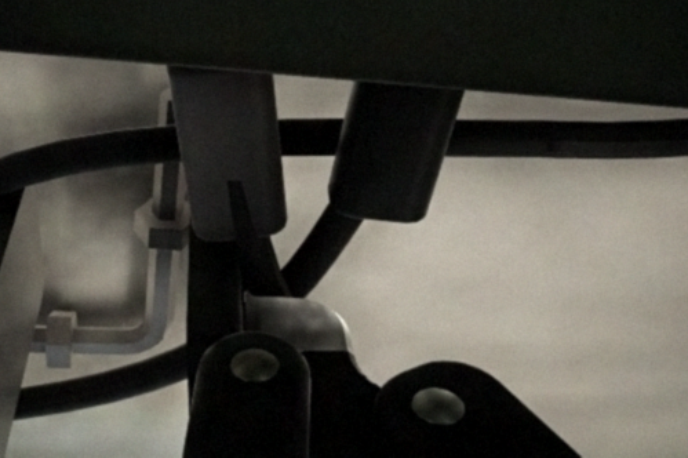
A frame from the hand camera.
### For alignment with the spot at 76,61, how should the TCP move across and up or down in its own frame?
Left: 5 mm, then up: 24 mm.

### How much should the hand move in the plane at right angles to the fingers to point right at the spot at 655,455?
Right: 101 mm, then down: 60 mm.

### how much further does the gripper need to advance to be level with the spot at 655,455
8 mm.

### Forward gap along the gripper's pointing direction between gripper tips and the spot at 76,61?
8 mm.

